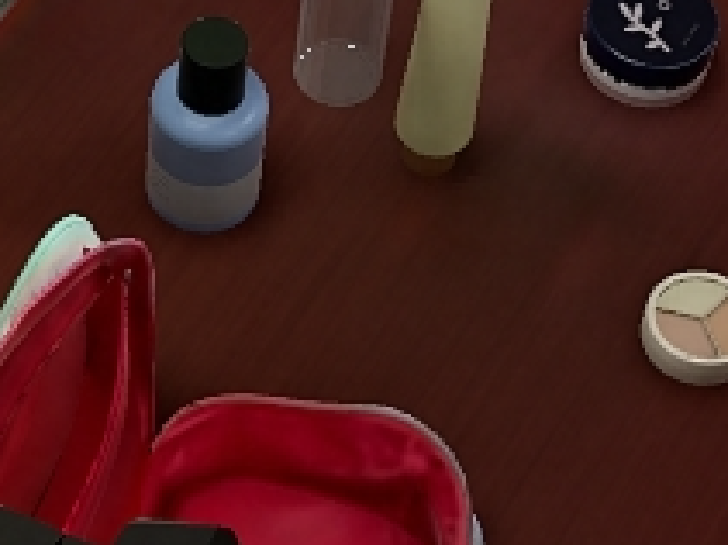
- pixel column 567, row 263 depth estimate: 1.26 meters
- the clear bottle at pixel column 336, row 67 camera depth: 1.28 meters
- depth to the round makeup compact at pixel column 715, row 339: 1.23 meters
